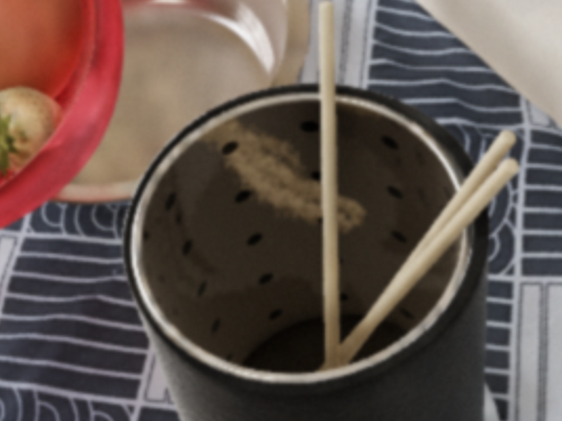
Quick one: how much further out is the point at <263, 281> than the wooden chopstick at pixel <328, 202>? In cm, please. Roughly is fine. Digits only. 7
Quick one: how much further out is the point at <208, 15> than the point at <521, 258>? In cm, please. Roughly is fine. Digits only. 10
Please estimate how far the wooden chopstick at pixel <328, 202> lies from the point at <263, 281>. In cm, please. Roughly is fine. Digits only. 8
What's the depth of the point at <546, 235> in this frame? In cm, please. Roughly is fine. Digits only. 54
